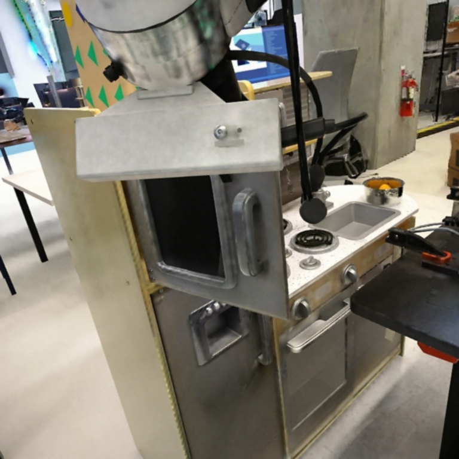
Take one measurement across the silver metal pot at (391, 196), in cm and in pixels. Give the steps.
Physical size ≈ 11.7 cm
Edge pixels: (364, 191), (402, 191)
Size in the image = 402 - 364 = 38 px
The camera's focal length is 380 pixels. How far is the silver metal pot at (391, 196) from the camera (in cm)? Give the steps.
Depth = focal length * physical size / size in the image = 380 * 11.7 / 38 = 117.0 cm
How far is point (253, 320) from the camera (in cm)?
80.6
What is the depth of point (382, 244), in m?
1.097
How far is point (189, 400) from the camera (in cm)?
73.6
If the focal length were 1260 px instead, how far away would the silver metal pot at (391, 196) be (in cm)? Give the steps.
Depth = focal length * physical size / size in the image = 1260 * 11.7 / 38 = 387.9 cm
